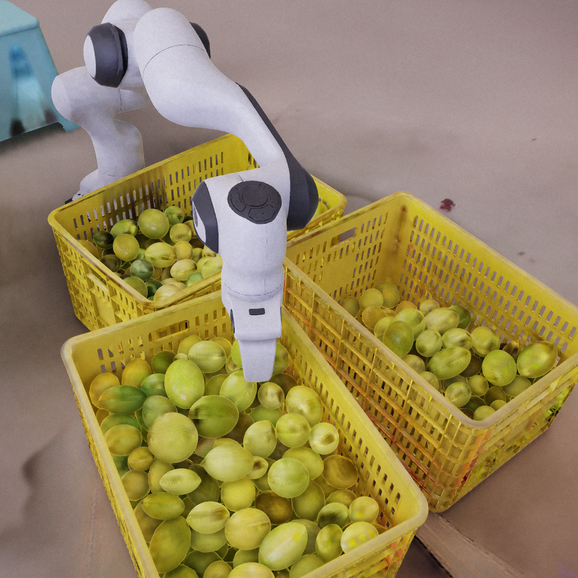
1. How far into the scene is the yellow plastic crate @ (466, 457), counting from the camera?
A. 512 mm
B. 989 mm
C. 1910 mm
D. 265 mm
B
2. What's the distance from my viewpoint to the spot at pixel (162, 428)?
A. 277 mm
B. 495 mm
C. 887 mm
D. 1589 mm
C
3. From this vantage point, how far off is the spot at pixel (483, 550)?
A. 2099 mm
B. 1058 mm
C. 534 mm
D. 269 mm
B
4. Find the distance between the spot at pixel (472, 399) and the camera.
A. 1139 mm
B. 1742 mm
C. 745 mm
A
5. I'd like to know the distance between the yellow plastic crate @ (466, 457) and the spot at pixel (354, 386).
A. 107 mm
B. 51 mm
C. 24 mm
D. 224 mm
D
